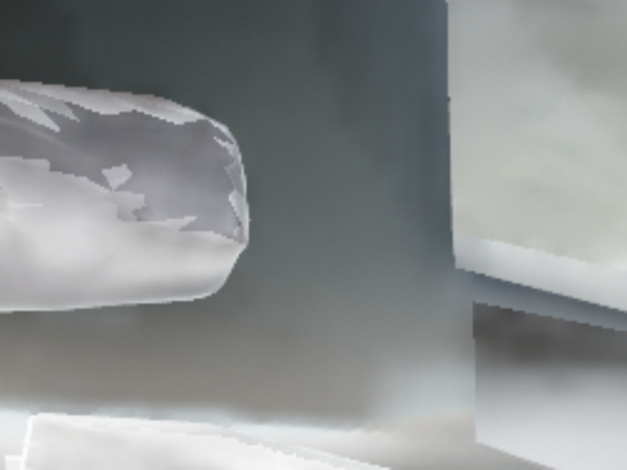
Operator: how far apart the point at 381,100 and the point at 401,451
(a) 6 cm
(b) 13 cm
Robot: b
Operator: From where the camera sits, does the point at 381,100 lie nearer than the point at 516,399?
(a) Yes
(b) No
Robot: b
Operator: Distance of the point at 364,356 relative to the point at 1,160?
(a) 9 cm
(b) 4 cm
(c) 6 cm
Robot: a
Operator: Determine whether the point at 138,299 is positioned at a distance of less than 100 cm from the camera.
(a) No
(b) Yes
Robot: b
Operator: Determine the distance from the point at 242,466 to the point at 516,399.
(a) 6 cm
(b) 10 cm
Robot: a
